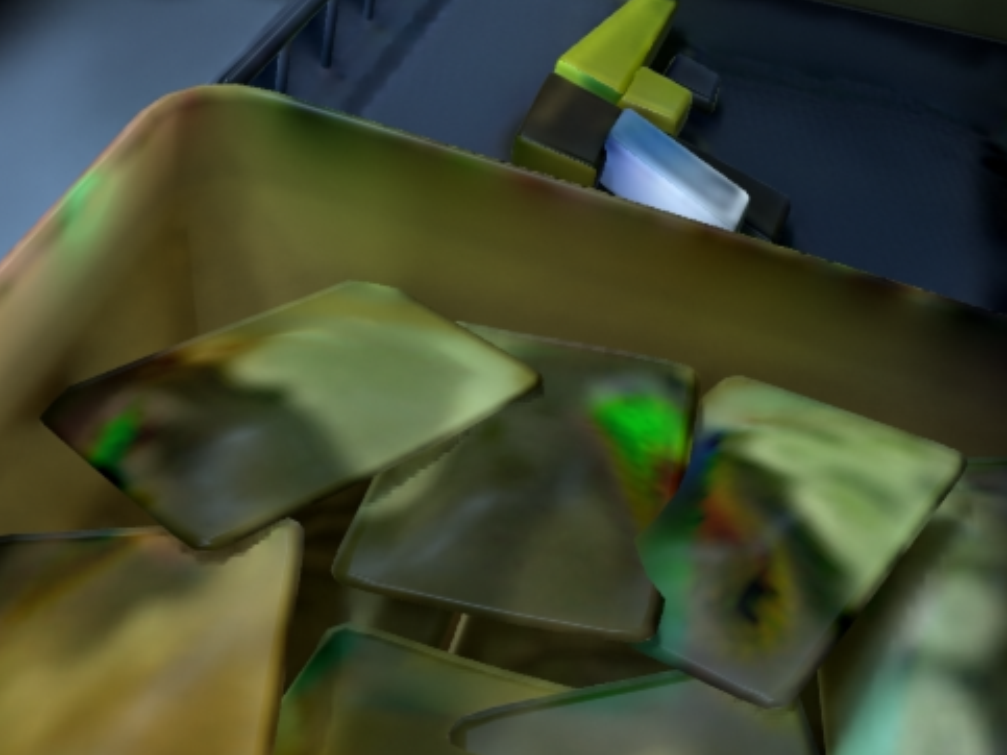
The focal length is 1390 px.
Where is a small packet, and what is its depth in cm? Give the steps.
Pixel: (732, 574)
Edges: (675, 493), (877, 588)
Apparent size = sqrt((877 - 675)^2 + (588 - 493)^2) = 223 px
True size: about 3.5 cm
Depth = focal length * true size / apparent size = 1390 * 3.5 / 223 = 21.8 cm
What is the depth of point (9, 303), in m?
0.197
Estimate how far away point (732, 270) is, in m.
0.248
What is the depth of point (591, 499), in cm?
21.1
